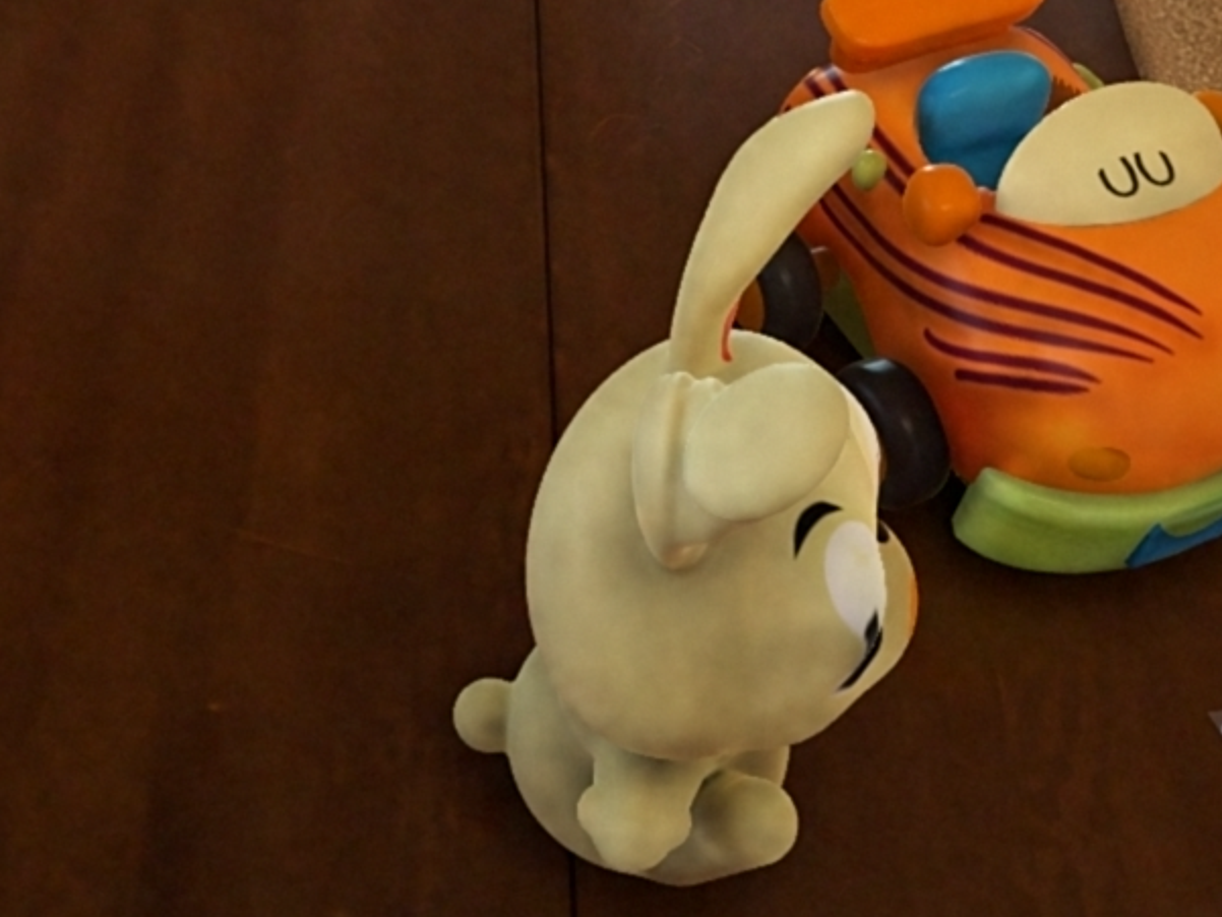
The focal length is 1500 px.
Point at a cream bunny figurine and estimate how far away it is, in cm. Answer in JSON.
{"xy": [708, 466], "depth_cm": 14.2}
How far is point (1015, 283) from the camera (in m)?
0.256
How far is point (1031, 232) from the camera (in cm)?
25.8
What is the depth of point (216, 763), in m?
0.259
